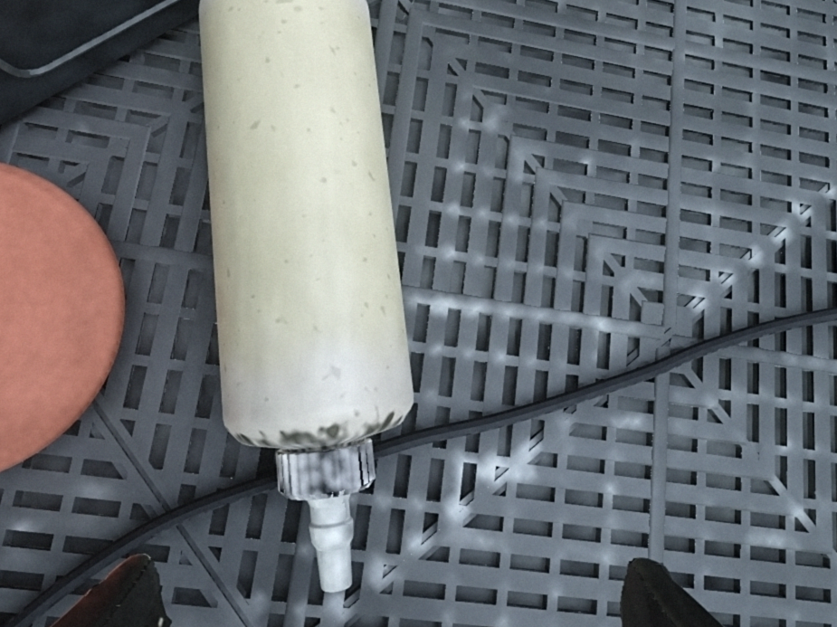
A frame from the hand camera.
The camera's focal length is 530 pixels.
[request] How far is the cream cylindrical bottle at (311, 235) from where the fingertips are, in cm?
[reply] 9.3 centimetres
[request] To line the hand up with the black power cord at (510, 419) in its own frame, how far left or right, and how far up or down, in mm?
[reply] Right by 45 millimetres, down by 51 millimetres
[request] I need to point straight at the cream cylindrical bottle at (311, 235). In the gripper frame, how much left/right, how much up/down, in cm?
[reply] Left by 2.4 centimetres, up by 3.3 centimetres
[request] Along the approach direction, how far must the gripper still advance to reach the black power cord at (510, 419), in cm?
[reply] 10.5 centimetres
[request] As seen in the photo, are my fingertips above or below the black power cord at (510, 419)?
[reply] Below
